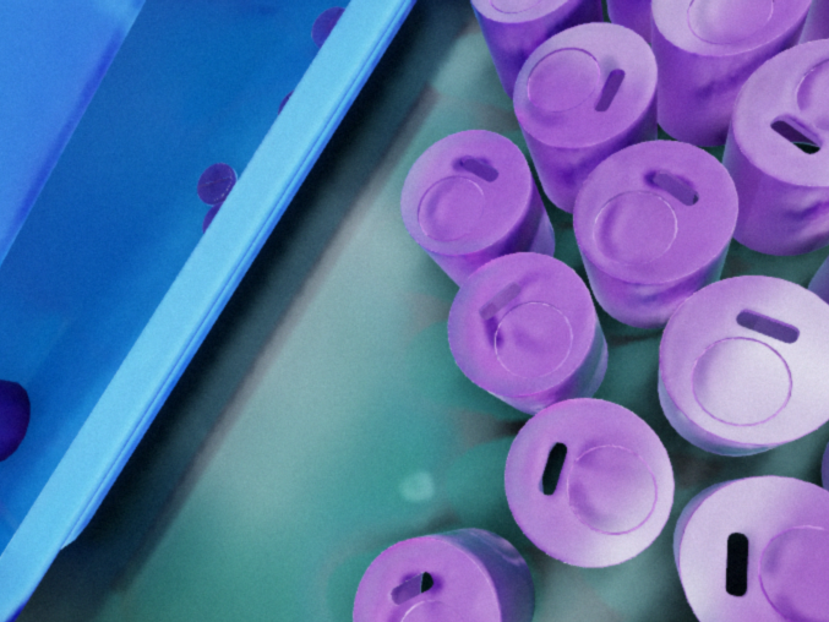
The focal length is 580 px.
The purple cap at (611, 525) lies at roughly 4 inches from the camera.
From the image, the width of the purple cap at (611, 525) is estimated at 1 inch.
